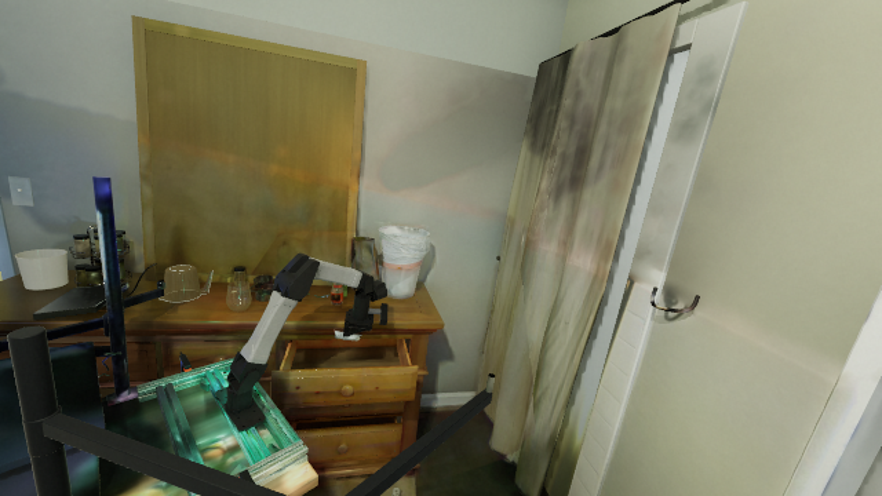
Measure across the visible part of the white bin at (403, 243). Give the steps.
True span ≈ 38.1 cm
Edges: (405, 225), (405, 298)
Apparent span = 298 − 225 = 73 px
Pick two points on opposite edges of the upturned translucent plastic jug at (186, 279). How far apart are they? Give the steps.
True span ≈ 14.6 cm
Edges: (182, 301), (190, 266)
Apparent span = √((190 − 182)² + (301 − 266)²) = 36 px
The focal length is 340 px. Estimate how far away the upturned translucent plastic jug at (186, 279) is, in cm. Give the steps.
Depth = focal length × true span / apparent span = 340 × 14.6 / 36 = 137.9 cm
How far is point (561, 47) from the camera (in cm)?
178.4
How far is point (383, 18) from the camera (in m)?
1.576
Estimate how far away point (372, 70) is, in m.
1.623
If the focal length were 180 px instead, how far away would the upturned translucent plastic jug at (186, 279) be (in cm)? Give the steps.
Depth = focal length × true span / apparent span = 180 × 14.6 / 36 = 73.0 cm
